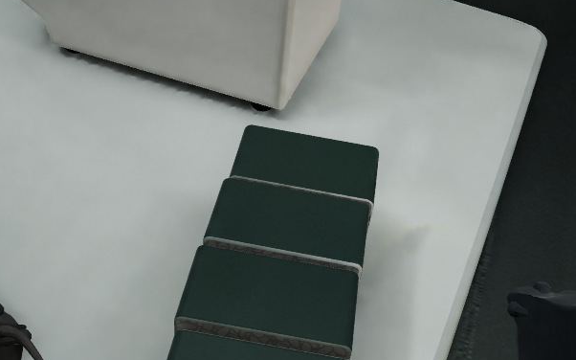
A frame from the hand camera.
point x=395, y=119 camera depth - 261 mm
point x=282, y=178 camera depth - 180 mm
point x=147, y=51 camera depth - 252 mm
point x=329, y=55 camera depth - 287 mm
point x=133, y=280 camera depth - 198 mm
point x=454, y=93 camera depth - 276 mm
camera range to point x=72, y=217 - 212 mm
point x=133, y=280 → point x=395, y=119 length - 114 mm
